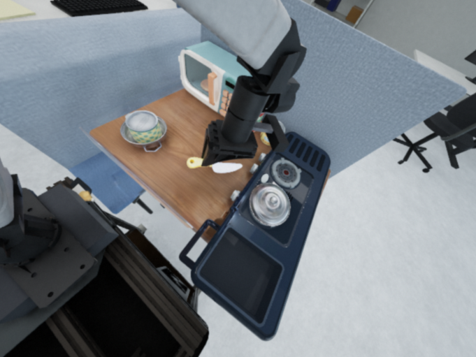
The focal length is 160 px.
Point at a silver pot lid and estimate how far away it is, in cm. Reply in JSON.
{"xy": [272, 206], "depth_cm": 32.7}
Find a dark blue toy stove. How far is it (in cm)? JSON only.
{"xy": [246, 263], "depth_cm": 30.8}
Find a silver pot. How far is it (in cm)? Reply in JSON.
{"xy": [152, 144], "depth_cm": 38.5}
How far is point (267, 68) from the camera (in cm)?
18.3
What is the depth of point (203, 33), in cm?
48.4
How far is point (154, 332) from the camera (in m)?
0.30
